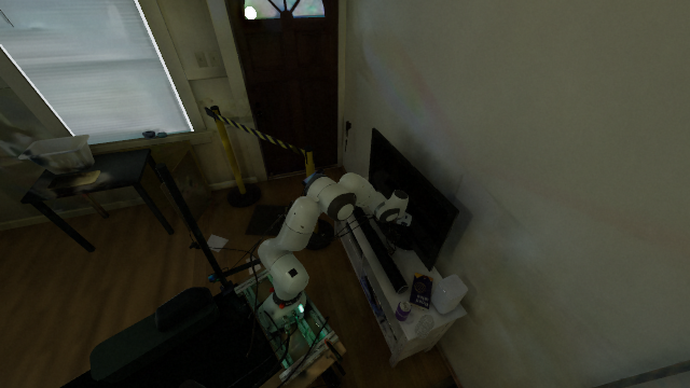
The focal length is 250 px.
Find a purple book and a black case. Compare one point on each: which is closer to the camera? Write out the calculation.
Purple book: at (417, 293), depth ≈ 139.2 cm
Black case: at (167, 312), depth ≈ 100.3 cm
Depths: 100.3 < 139.2
Closer: black case
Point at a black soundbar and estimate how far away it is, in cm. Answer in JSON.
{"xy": [392, 276], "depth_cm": 142.3}
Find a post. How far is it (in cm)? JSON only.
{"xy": [244, 194], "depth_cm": 279.7}
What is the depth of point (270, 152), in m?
2.833
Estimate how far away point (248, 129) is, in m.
1.988
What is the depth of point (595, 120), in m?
0.700
